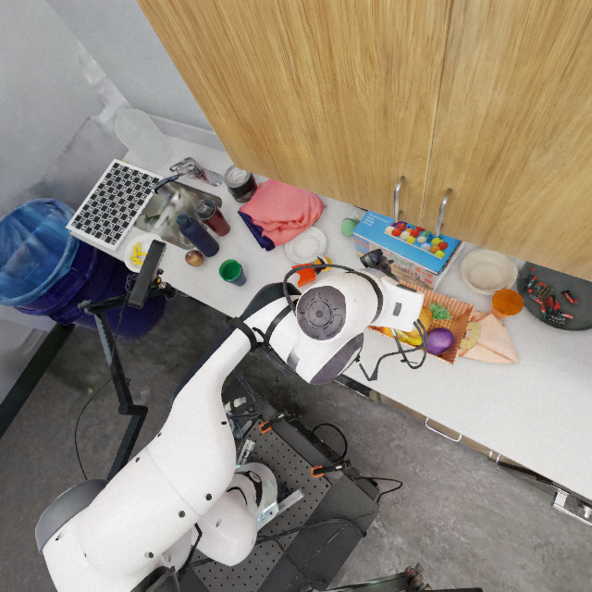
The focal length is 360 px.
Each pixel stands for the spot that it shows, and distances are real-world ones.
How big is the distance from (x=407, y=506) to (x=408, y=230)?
1376mm

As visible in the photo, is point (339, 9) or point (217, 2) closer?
point (339, 9)

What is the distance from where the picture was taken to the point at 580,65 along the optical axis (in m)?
0.330

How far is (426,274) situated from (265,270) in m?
0.573

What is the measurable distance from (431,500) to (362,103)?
1810mm

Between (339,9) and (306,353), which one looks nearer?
(339,9)

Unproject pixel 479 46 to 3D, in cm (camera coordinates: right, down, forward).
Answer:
(18.2, -24.7, 35.8)

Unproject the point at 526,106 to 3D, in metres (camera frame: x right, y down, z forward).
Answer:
(0.248, -0.203, 0.388)

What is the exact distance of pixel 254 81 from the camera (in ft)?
1.846

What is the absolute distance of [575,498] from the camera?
3.333 ft

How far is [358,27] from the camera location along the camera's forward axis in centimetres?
39.9

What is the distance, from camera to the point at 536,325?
105.1 cm

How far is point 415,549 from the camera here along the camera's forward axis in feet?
5.431

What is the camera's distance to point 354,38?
413 mm

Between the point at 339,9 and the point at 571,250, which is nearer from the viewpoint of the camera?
the point at 339,9

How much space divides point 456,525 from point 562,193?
5.627ft

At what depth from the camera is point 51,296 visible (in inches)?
65.64

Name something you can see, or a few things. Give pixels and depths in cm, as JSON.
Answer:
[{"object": "pink folded cloth", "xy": [288, 215], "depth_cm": 132.0}, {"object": "checkered calibration board", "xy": [115, 194], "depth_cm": 163.7}, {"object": "pale grey container", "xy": [131, 129], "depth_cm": 147.0}]
